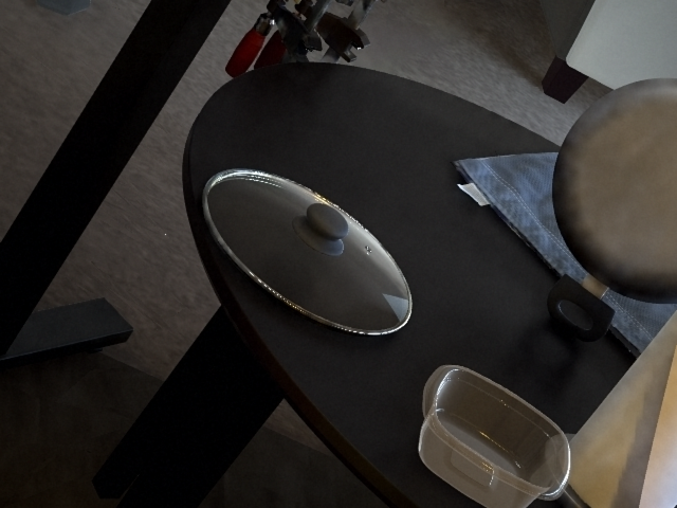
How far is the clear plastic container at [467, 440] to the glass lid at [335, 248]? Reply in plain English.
The distance is about 0.27m.
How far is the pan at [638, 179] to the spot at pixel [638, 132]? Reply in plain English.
The distance is about 0.05m.
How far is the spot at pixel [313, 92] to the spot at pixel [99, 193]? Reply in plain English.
The distance is about 0.45m.
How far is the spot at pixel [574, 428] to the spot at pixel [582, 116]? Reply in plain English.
The distance is about 0.38m.
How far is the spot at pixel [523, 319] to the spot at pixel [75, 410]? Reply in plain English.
The distance is about 0.95m.
